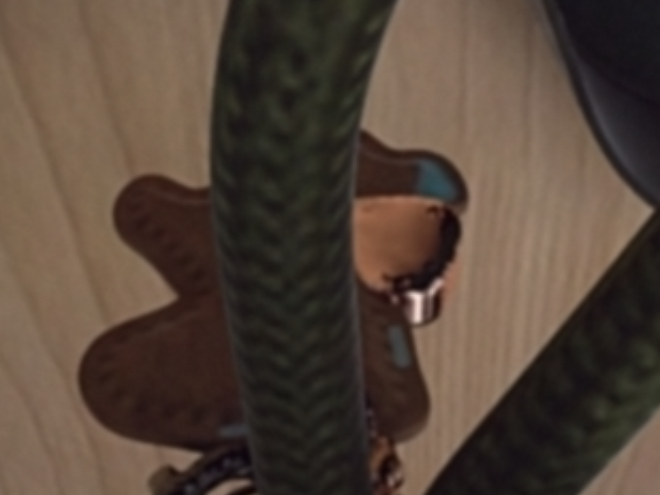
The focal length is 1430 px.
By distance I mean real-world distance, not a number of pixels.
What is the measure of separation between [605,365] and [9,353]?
18.0 centimetres

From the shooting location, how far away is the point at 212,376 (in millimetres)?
143

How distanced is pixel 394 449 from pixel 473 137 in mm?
101

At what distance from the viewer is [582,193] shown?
25.1cm

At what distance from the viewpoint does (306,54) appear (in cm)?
6.0

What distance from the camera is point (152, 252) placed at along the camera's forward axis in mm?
160

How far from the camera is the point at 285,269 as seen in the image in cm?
6.9

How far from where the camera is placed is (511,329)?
28.0 cm

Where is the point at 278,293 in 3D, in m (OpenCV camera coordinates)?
(-0.003, 0.002, 0.070)

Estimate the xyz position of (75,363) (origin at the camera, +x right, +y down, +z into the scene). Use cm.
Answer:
(-4.4, 2.0, 25.0)

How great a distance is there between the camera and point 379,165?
173 mm

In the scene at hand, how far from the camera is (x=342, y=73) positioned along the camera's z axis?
2.40 inches

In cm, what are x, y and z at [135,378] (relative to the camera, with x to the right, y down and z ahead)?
(-1.9, 1.3, 14.3)

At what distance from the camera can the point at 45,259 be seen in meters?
0.23
